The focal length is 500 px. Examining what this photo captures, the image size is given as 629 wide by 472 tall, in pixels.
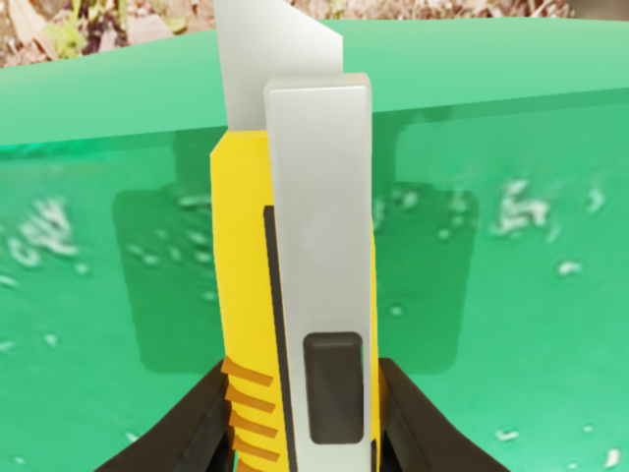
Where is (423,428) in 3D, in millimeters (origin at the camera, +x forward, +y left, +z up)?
(75, -16, -29)

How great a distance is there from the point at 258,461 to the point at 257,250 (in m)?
0.047

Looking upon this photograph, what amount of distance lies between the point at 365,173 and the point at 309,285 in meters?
0.020

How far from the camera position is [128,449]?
0.228 feet

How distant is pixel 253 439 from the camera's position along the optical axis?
97mm

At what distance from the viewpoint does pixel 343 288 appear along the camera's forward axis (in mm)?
80

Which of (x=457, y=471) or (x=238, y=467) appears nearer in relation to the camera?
(x=457, y=471)

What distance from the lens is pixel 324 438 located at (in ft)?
0.298

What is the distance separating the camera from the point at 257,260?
80mm

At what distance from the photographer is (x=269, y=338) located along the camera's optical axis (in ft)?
0.285

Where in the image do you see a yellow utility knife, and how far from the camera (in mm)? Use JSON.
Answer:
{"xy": [284, 195], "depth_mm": 73}

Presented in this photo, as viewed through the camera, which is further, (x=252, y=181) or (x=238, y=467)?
(x=238, y=467)

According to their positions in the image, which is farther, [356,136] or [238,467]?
[238,467]

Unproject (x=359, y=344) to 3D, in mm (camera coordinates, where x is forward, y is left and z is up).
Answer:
(82, -7, -18)

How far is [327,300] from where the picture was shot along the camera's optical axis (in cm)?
8.1

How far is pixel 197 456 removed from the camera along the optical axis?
0.076 metres

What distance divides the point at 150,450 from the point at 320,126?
0.050 m
